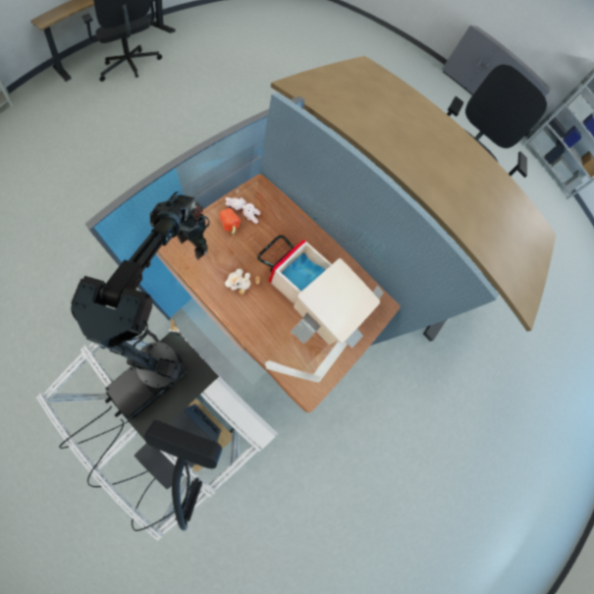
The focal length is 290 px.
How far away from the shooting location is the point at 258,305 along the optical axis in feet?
2.449

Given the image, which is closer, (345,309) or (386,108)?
(345,309)

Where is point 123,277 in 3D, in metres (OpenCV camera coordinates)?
(-0.224, -0.025, 0.333)

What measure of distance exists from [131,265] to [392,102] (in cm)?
137.1

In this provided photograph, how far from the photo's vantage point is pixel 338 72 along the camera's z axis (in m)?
1.145

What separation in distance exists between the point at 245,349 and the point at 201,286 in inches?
7.79

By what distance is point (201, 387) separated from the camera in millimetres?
655

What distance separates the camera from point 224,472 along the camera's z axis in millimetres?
626

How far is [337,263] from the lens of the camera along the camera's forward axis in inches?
27.92

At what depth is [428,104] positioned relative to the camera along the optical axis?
1.222m

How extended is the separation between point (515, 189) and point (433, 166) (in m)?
0.606

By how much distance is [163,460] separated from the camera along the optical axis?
784mm

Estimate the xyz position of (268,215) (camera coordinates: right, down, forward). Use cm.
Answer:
(-8.2, -23.7, 82.9)

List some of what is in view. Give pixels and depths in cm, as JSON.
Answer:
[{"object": "drawer cabinet", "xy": [347, 302], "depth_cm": 68.5}]

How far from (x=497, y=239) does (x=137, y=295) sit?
125.9 centimetres

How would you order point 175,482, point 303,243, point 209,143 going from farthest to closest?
point 209,143
point 303,243
point 175,482

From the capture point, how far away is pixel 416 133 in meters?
1.099
